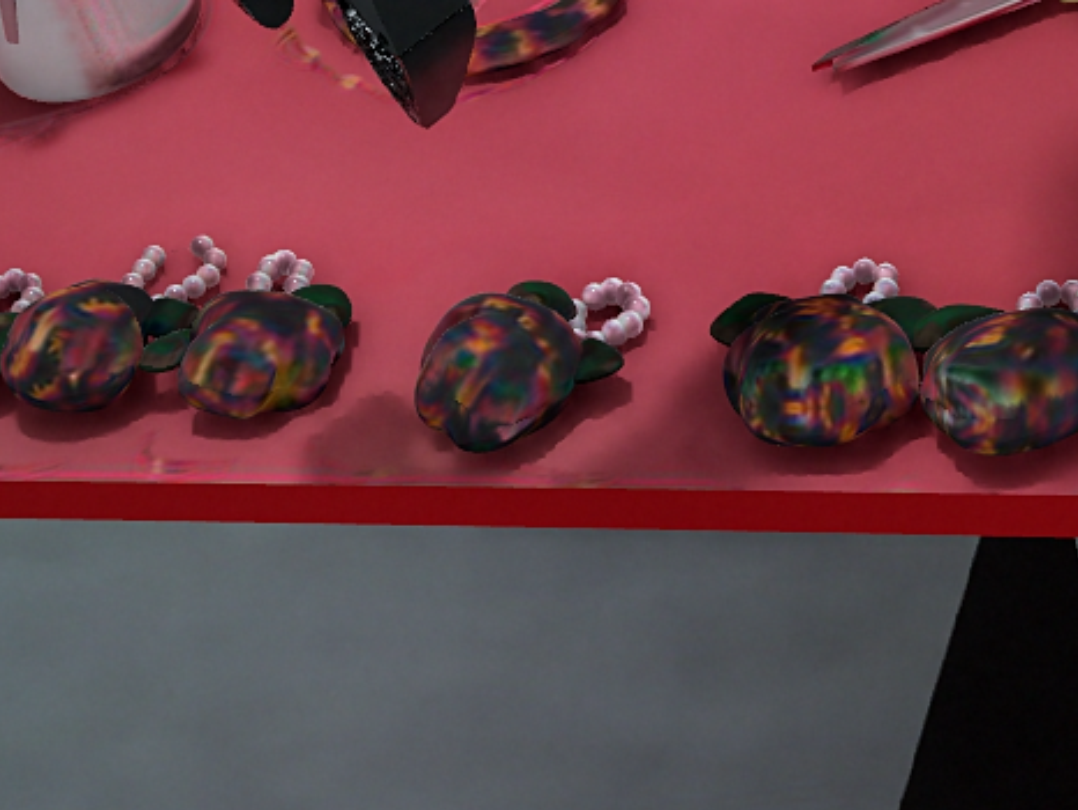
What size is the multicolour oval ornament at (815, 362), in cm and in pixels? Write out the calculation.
Actual span: about 6.1 cm
Endpoints: (724, 390), (913, 332)
Apparent span = sqrt((913 - 724)^2 + (390 - 332)^2) = 198 px
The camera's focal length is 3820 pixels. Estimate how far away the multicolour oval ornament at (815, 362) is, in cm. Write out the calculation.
Distance = focal length * actual span / apparent span = 3820 * 6.1 / 198 = 117.7 cm
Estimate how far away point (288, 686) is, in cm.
223.7
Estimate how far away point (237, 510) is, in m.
1.251
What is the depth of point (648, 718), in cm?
214.1
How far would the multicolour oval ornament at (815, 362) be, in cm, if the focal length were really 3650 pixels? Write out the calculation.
Distance = focal length * actual span / apparent span = 3650 * 6.1 / 198 = 112.4 cm
